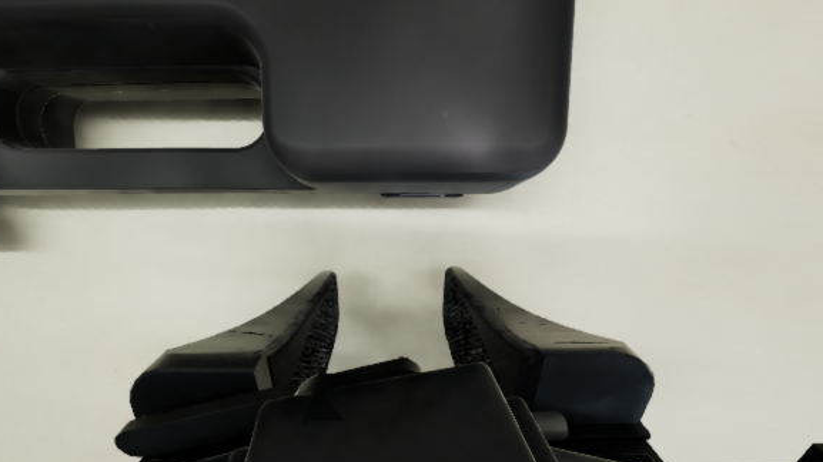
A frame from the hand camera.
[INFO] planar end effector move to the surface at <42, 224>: left 16 cm / up 2 cm
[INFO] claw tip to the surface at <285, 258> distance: 5 cm
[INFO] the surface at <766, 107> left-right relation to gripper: right
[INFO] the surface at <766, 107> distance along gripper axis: 3 cm
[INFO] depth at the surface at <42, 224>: 14 cm
